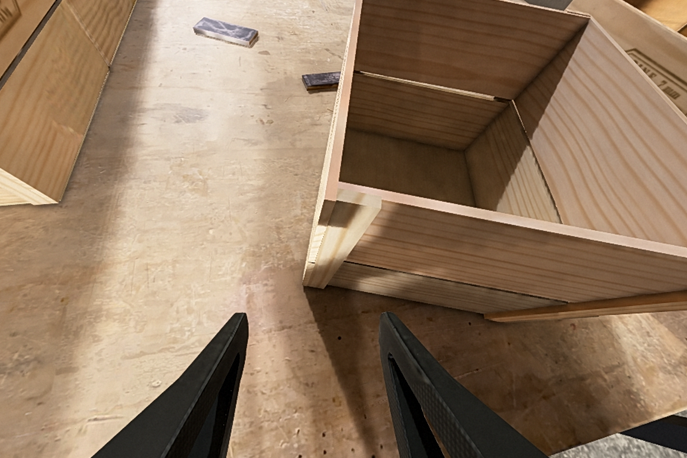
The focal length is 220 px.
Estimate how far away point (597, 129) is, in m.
0.251
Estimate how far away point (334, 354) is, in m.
0.287
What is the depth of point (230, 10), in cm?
66.9
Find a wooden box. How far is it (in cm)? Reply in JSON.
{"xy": [487, 234], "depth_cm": 13.7}
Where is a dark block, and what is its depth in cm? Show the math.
Location: (227, 30)
Edges: (196, 23), (255, 38)
Apparent size = √((255 − 196)² + (38 − 23)²) = 61 px
Physical size ≈ 16.0 cm
Distance from the camera = focal length × physical size / apparent size = 220 × 16.0 / 61 = 57.7 cm
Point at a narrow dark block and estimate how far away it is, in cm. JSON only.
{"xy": [323, 81], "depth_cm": 53.1}
